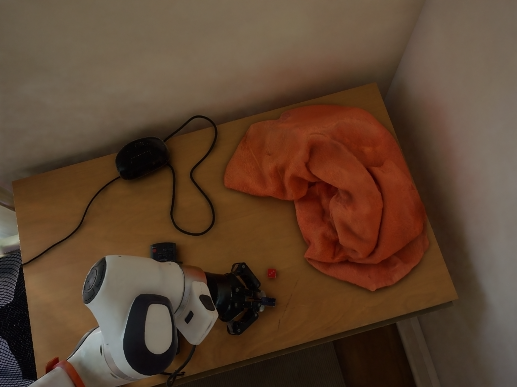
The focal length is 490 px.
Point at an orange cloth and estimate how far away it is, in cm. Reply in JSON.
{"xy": [368, 234], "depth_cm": 87.6}
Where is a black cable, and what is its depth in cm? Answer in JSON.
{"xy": [213, 143], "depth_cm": 102.6}
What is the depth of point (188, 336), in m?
0.76
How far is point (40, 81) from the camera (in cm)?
78.8
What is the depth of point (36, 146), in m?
0.98
